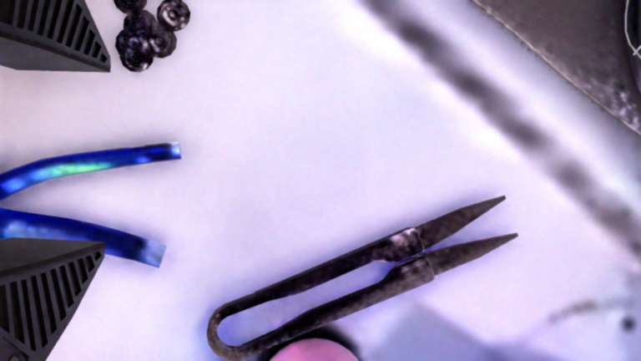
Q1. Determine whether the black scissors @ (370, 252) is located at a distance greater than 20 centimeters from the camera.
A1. Yes

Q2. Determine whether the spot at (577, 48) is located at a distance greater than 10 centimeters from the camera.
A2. Yes

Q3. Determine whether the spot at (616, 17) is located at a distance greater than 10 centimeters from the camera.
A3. Yes

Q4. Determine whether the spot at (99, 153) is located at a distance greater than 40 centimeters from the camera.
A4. No

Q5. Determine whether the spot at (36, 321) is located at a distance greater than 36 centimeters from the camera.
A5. No

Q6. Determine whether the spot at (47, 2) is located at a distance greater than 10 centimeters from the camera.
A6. Yes

